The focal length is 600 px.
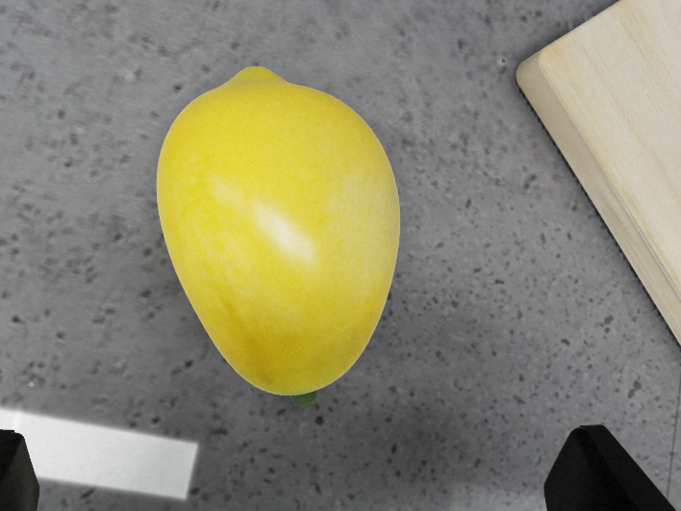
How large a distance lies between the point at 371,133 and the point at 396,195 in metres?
0.018

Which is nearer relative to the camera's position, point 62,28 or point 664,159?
point 62,28

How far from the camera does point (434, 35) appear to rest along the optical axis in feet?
0.725

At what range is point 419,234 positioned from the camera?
214 millimetres

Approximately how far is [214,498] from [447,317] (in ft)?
0.320

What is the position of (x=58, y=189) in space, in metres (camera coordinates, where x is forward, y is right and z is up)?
(0.178, -0.087, 0.020)

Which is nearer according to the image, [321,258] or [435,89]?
[321,258]

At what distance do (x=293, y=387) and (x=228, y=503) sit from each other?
61 mm

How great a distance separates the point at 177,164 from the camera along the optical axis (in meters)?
0.142

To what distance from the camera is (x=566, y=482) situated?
0.365 feet

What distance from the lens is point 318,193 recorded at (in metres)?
0.138

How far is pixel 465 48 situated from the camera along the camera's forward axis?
224 millimetres

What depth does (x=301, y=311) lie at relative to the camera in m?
0.140

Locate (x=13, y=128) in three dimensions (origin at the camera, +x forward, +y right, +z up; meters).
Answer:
(0.175, -0.100, 0.039)

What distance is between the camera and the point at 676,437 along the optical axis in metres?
0.240

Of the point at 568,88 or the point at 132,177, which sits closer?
the point at 132,177

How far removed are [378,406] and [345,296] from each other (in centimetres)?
7.5
